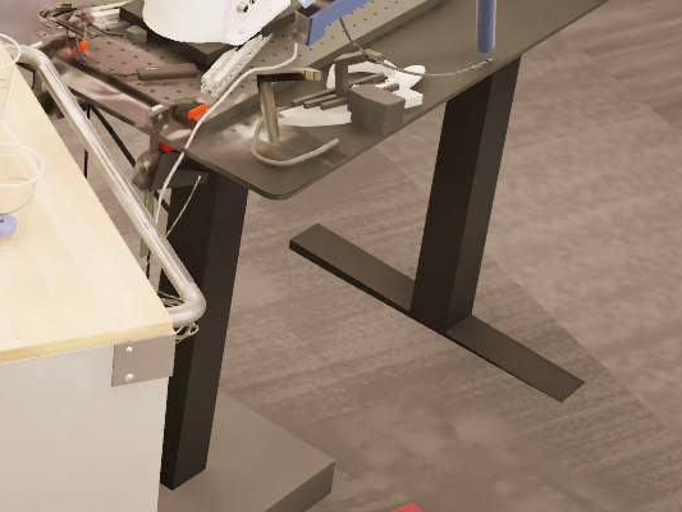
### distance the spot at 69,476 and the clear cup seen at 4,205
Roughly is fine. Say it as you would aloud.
Thirty-four centimetres.

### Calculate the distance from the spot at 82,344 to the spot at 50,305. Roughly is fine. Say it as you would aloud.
Seven centimetres.

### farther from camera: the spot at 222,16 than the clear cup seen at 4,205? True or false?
True.

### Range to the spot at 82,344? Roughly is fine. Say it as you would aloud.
Three hundred twenty centimetres.

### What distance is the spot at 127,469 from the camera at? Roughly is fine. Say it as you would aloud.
Three hundred thirty-four centimetres.

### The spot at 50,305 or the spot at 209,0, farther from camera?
The spot at 209,0.

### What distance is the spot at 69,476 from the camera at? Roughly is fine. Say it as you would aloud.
Three hundred thirty-one centimetres.

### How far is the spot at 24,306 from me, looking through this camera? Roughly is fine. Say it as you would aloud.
Three hundred twenty-three centimetres.

